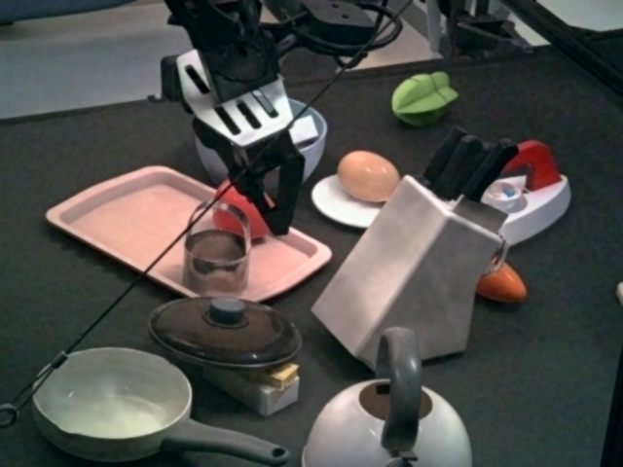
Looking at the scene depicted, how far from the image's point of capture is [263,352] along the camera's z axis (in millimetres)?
1560

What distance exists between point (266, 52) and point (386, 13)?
0.337 feet

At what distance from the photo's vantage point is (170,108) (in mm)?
2010

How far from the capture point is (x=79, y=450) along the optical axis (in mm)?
1485

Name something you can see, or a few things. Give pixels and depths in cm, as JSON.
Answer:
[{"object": "frying pan", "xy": [114, 411], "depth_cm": 155.8}, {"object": "dark pot lid", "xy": [208, 333], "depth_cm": 157.1}, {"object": "metal ring", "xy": [219, 263], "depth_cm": 169.0}, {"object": "brown egg", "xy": [354, 177], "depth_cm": 185.3}]

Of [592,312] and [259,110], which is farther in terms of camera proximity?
[592,312]

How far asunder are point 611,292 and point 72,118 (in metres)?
0.55

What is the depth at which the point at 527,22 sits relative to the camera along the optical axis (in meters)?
2.26

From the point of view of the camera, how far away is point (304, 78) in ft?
6.88

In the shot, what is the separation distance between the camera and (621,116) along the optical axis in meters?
2.08

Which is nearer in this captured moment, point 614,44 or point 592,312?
point 592,312

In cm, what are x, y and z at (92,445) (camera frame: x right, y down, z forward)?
(-15.6, 15.1, 147.9)

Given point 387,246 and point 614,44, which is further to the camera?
point 614,44

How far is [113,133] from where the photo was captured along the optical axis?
76.92 inches

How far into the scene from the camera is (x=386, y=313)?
160.6 cm

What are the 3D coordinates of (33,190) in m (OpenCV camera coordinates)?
(-0.247, -0.038, 1.847)

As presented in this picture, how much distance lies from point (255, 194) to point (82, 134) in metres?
0.49

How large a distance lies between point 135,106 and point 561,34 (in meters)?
0.48
